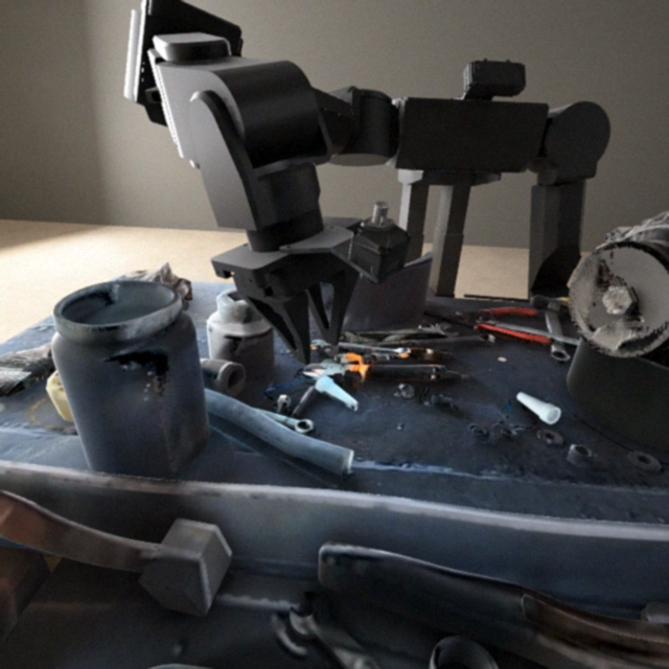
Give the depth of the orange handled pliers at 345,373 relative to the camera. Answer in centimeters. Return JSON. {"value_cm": 38.7}
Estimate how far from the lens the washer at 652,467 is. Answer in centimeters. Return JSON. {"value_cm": 30.5}
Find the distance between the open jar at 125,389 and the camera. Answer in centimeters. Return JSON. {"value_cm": 23.6}
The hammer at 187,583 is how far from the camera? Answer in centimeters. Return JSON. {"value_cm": 18.6}
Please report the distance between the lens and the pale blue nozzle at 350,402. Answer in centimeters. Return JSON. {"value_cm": 35.7}
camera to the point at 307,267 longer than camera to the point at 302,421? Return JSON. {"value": false}
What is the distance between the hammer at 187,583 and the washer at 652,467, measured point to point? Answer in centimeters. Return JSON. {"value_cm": 32.6}
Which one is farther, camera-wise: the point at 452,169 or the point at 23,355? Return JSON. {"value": "point at 452,169"}
